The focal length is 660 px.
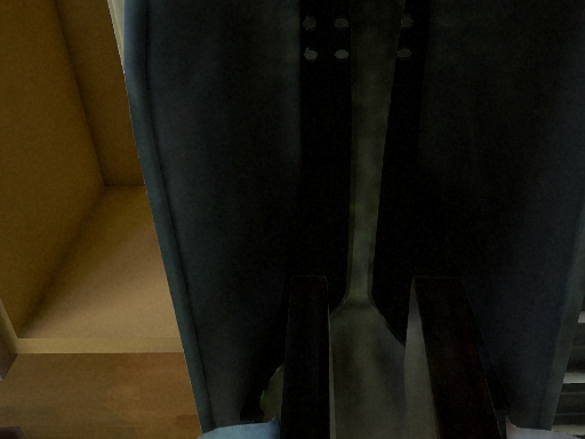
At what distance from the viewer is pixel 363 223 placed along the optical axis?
12.1 centimetres

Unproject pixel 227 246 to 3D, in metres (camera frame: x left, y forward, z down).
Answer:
(0.010, 0.100, 0.004)

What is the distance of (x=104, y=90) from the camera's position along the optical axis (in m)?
0.489

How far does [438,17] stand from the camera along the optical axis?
0.501ft

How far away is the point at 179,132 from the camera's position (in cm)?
8.0

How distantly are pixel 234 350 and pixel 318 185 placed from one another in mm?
78

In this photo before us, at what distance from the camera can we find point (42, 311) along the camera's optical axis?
0.400 metres

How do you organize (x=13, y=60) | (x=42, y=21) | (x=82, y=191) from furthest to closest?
(x=82, y=191) > (x=42, y=21) > (x=13, y=60)

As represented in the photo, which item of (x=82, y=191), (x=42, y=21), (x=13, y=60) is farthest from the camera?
(x=82, y=191)

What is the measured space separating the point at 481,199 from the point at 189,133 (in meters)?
0.061

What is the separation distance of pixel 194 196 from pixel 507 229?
0.170 ft

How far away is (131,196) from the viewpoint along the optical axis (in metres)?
0.517

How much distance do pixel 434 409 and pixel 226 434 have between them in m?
0.024

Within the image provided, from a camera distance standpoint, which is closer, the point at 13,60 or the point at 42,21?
the point at 13,60

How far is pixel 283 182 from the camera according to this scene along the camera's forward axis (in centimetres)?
13.8

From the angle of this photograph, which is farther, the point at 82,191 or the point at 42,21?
the point at 82,191

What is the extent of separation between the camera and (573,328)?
87 mm

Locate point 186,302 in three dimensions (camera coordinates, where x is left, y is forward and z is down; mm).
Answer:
(14, 86, 11)

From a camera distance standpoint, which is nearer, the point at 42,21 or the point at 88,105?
the point at 42,21

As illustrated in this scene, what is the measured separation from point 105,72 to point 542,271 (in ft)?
1.440

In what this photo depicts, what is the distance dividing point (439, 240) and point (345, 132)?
4.5 cm

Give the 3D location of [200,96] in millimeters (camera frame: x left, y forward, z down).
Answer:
(12, 85, -16)

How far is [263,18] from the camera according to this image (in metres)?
0.109
